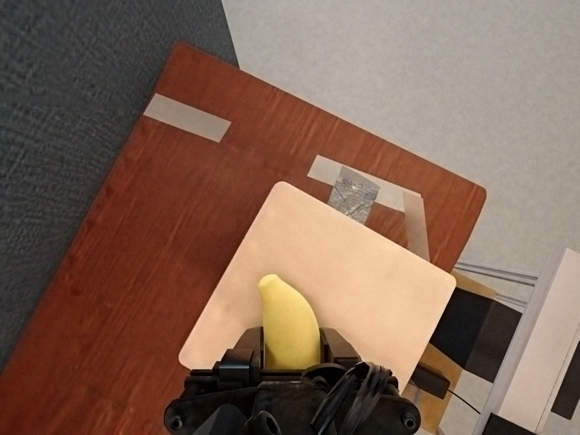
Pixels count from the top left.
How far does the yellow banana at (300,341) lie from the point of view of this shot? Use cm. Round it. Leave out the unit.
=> 14
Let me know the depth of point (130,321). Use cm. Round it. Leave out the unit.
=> 28
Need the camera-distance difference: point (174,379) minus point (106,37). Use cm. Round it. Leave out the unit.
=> 6
